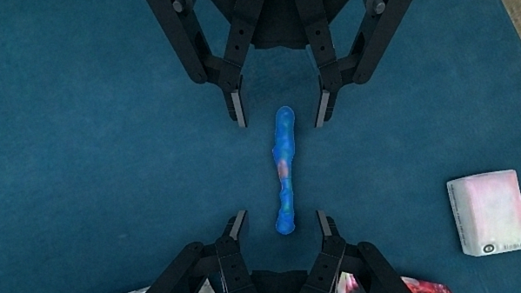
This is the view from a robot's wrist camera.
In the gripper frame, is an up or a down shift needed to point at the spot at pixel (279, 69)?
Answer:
Up.
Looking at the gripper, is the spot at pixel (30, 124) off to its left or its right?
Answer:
Left.
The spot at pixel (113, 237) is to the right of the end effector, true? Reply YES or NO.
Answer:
NO.
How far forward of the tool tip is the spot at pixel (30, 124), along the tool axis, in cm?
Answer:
7.7 cm.
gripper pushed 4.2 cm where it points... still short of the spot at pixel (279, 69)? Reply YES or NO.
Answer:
YES.
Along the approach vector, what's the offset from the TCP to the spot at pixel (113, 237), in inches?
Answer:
1.0 in.
